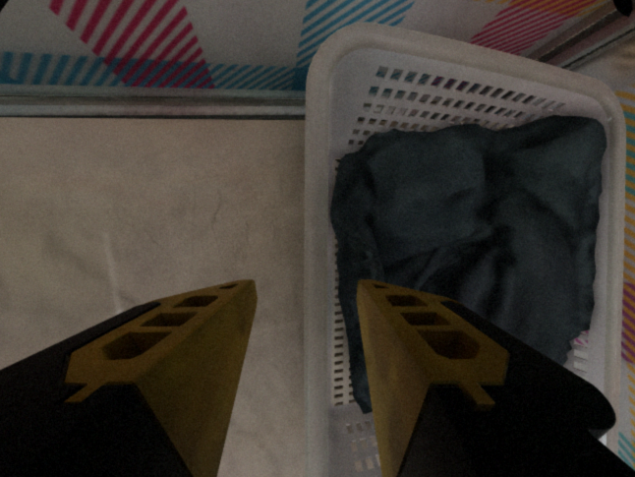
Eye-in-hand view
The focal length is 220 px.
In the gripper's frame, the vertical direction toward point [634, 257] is down.
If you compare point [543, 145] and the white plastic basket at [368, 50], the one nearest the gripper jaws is the white plastic basket at [368, 50].
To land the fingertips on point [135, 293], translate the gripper 15.5cm to the left, 6.4cm down and 7.0cm forward.
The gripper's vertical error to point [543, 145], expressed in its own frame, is 5.3cm up.
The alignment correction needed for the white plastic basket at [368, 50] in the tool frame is 3.4cm to the right and 10.7cm up.
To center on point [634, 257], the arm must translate right.
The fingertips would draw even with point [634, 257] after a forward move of 11.2cm.
